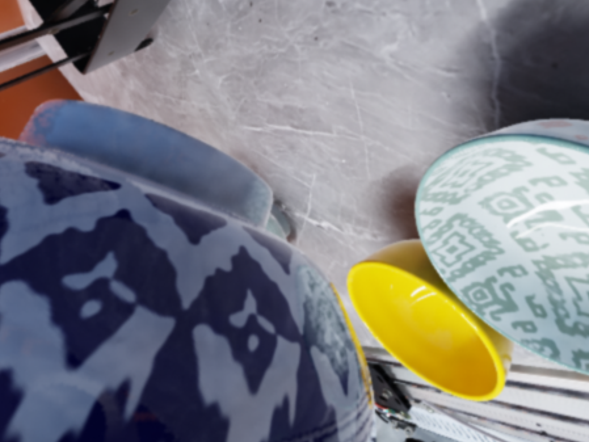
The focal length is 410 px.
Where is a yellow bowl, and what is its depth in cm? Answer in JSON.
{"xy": [444, 327], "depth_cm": 30.1}
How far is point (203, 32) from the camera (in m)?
0.338
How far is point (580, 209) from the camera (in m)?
0.190
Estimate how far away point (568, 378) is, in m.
0.287
